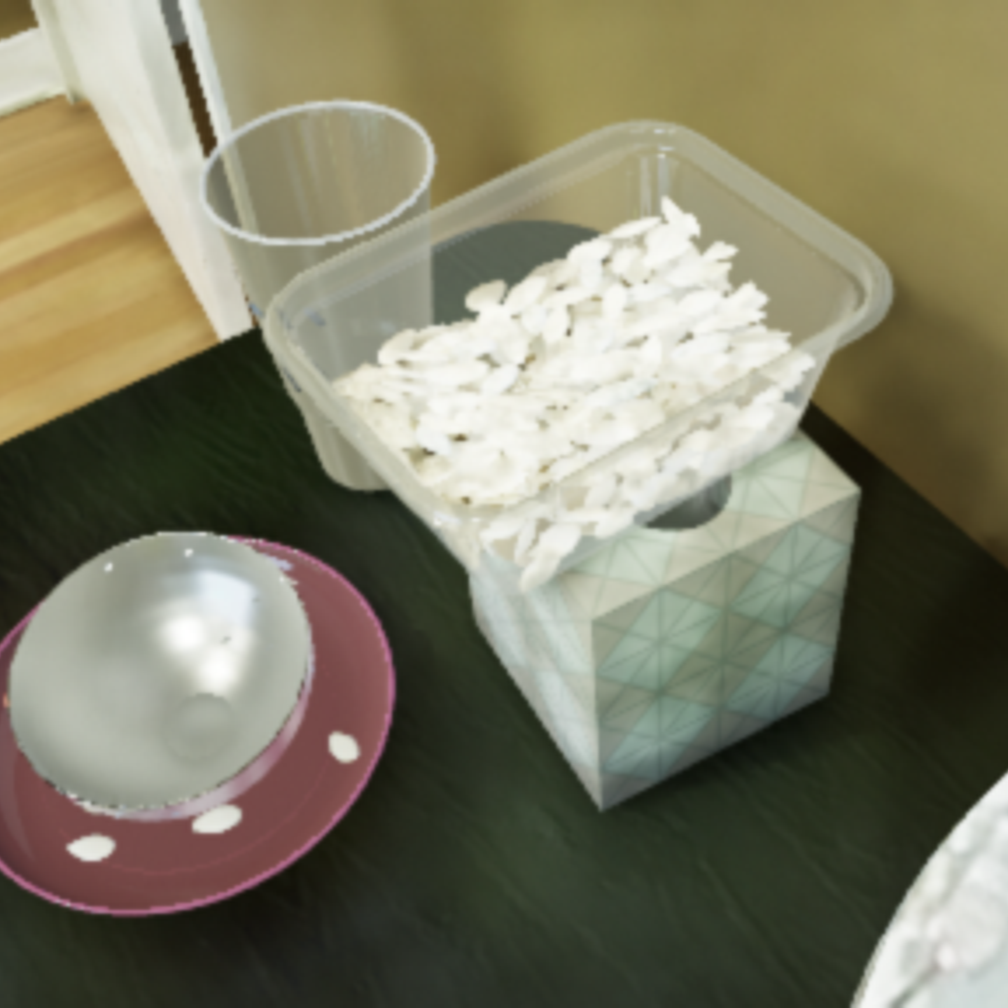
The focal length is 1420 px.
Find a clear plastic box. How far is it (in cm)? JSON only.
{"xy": [530, 204], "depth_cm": 53.0}
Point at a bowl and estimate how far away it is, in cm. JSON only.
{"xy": [218, 628], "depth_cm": 62.1}
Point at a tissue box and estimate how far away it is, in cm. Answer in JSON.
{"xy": [705, 600], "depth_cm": 50.3}
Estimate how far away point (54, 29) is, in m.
2.19
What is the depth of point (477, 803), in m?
0.58
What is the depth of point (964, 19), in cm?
52.0
